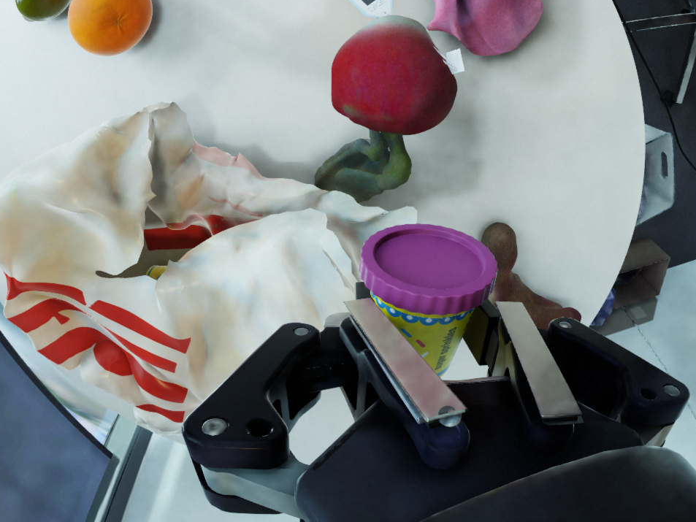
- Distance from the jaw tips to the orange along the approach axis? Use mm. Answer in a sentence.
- Along the tool axis, the orange sits beyond the tool tip by 99 millimeters.
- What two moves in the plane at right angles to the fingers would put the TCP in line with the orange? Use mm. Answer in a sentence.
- To point right at the orange, I need to shift 221 millimeters to the left and 177 millimeters up.
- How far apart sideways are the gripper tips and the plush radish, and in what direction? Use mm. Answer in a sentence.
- To be in line with the plush radish, the fingertips should slide 9 millimeters to the right.
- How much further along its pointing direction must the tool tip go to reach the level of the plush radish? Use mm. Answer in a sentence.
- The axial distance from the jaws to the plush radish is 65 millimeters.
